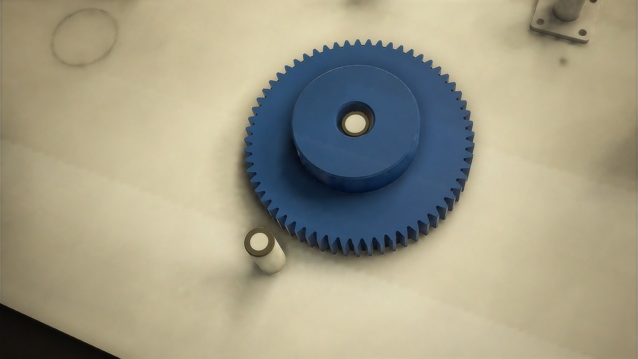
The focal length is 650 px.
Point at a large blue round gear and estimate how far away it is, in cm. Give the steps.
Pixel: (383, 186)
Edges: (248, 119), (468, 175)
Span in the image = √((468 − 248)² + (175 − 119)²) = 227 px
True span ≈ 6.3 cm
Distance from the camera = focal length × true span ÷ span in the image = 650 × 6.3 ÷ 227 = 18.0 cm
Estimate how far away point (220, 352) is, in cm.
16.9
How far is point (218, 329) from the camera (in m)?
0.171
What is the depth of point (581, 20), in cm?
19.2
